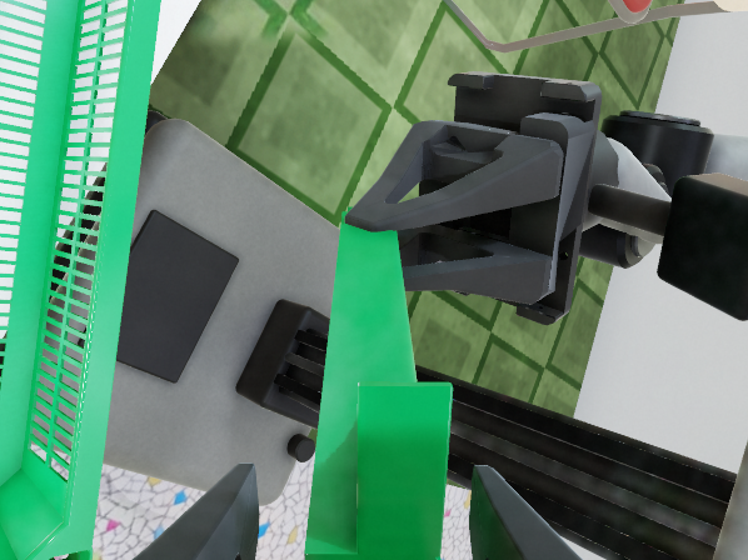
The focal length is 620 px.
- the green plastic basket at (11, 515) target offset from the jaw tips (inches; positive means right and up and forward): (-6.0, -4.9, +4.5)
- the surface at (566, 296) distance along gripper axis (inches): 6.2
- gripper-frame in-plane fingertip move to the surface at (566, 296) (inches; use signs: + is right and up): (+3.3, -1.5)
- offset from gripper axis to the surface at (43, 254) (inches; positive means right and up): (-5.8, -1.1)
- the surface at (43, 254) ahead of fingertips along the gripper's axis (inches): 6.8
